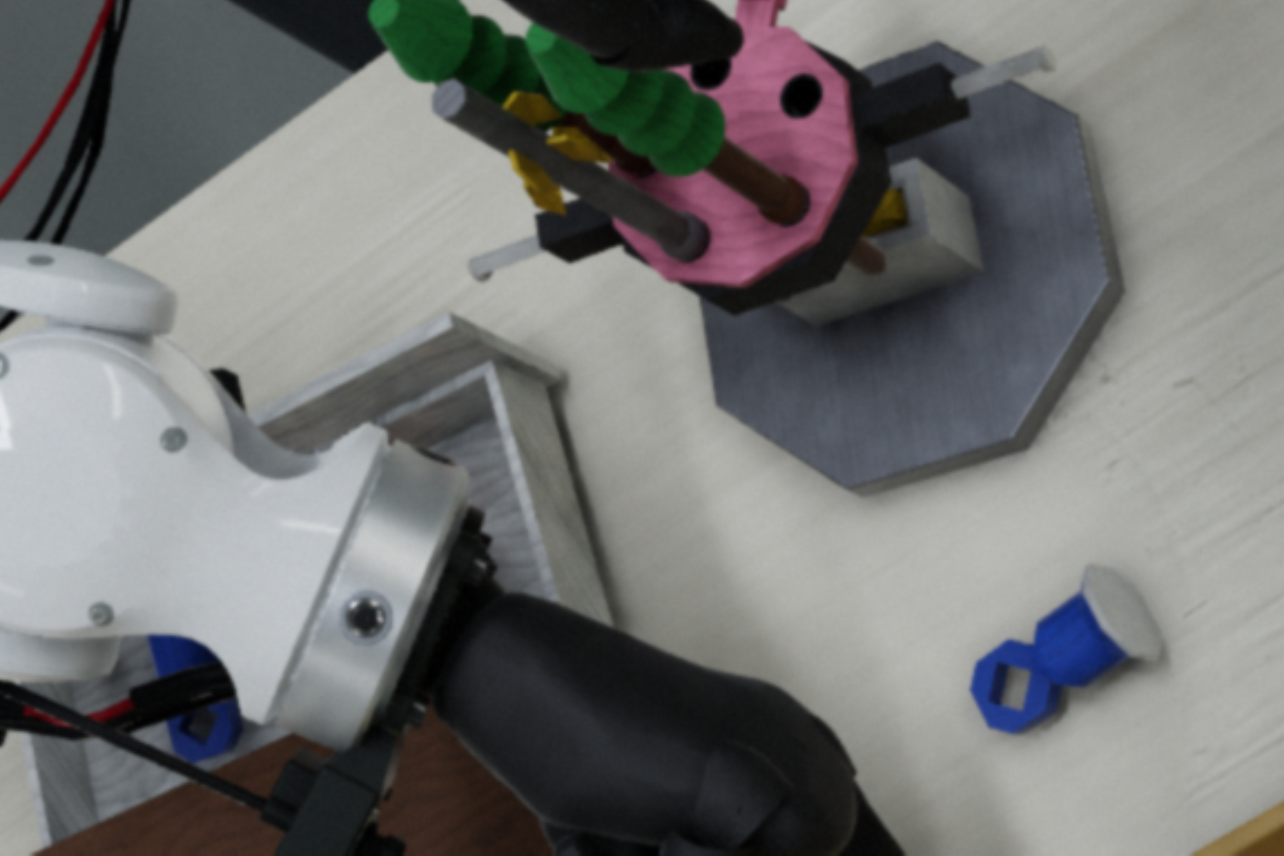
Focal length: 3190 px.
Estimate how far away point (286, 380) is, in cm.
112.6
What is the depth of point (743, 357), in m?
1.017
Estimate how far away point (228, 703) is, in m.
1.072
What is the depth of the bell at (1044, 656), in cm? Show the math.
True span ~ 5.8 cm
Endpoints: (974, 697), (1143, 599)
Apparent span = sqrt((1143 - 974)**2 + (697 - 599)**2) = 195 px
Distance from the camera = focal length * true span / apparent span = 3190 * 5.8 / 195 = 94.9 cm
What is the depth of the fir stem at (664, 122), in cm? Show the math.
True span ~ 2.2 cm
Endpoints: (643, 156), (689, 84)
Apparent span = sqrt((689 - 643)**2 + (156 - 84)**2) = 85 px
Distance from the camera = focal length * true span / apparent span = 3190 * 2.2 / 85 = 82.6 cm
